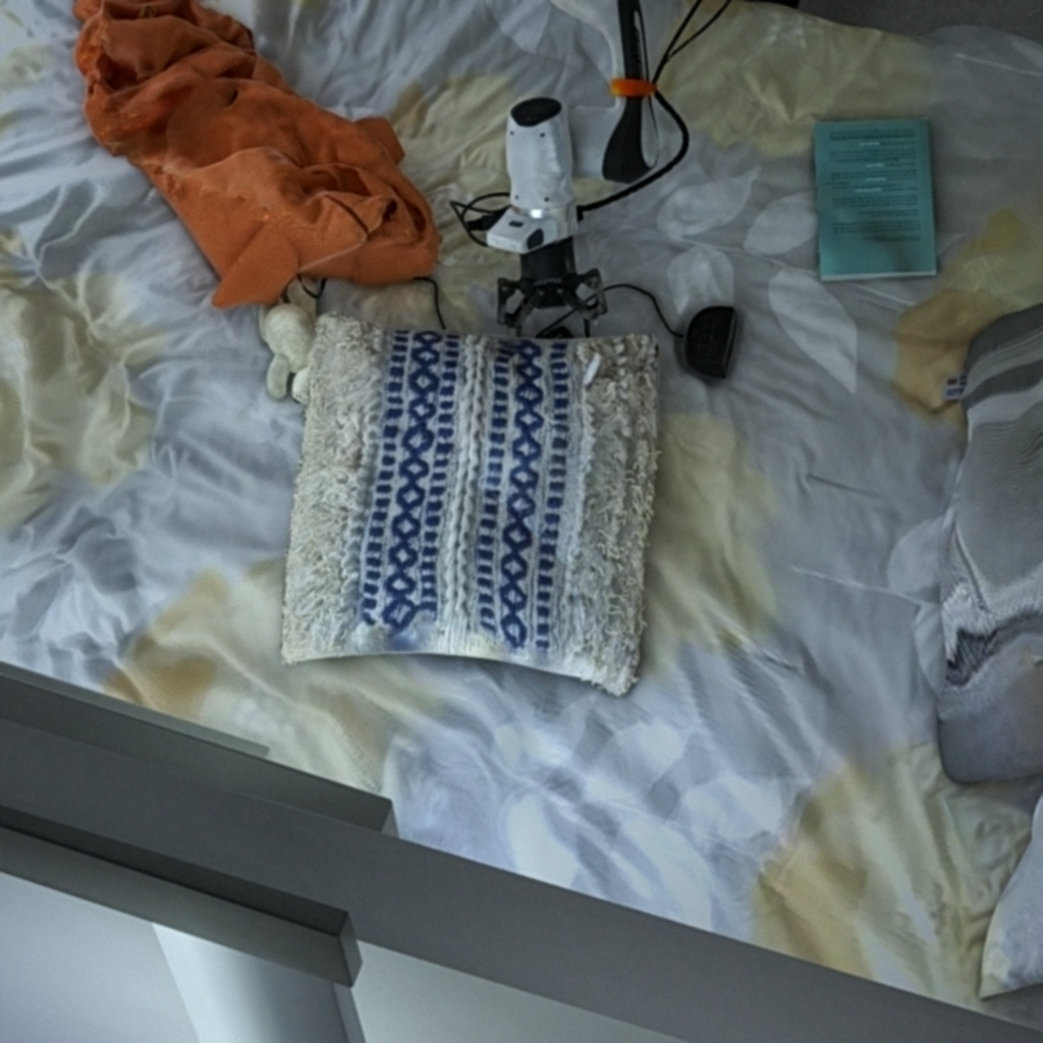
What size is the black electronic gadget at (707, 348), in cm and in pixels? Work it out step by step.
Physical size ≈ 9.8 cm
Edges: (702, 374), (716, 305)
Size in the image = √((716 − 702)² + (374 − 305)²) = 70 px
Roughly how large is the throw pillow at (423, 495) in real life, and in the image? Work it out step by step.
Physical size ≈ 48.0 cm
Edges: (295, 484), (653, 515)
Size in the image = √((653 − 295)² + (515 − 484)²) = 359 px
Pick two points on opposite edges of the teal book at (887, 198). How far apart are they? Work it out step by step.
Physical size ≈ 16.1 cm
Edges: (817, 202), (932, 196)
Size in the image = √((932 − 817)² + (202 − 196)²) = 115 px
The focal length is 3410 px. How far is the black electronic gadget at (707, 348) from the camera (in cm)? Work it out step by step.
Distance = focal length × physical size / size in the image = 3410 × 9.8 / 70 = 477.4 cm
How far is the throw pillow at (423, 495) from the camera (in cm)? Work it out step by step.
Distance = focal length × physical size / size in the image = 3410 × 48.0 / 359 = 455.9 cm
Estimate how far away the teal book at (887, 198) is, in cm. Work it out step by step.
Distance = focal length × physical size / size in the image = 3410 × 16.1 / 115 = 477.4 cm
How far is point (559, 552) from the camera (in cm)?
447.7
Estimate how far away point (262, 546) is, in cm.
460.9
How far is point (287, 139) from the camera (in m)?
4.798
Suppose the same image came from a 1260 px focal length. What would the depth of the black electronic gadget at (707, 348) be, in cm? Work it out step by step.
Distance = focal length × physical size / size in the image = 1260 × 9.8 / 70 = 176.4 cm
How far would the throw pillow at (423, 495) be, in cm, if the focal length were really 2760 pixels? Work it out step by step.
Distance = focal length × physical size / size in the image = 2760 × 48.0 / 359 = 369.0 cm
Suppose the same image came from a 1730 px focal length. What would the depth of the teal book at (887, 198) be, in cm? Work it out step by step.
Distance = focal length × physical size / size in the image = 1730 × 16.1 / 115 = 242.2 cm
